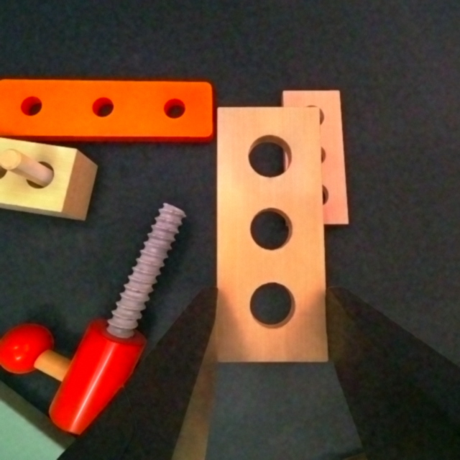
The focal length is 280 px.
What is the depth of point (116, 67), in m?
0.155
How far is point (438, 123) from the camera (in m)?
0.149
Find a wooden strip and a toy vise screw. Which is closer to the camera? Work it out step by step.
Wooden strip: at (66, 114), depth ≈ 14.4 cm
Toy vise screw: at (97, 370), depth ≈ 10.8 cm
Compare the depths: 10.8 < 14.4
Answer: toy vise screw
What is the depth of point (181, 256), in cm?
13.9
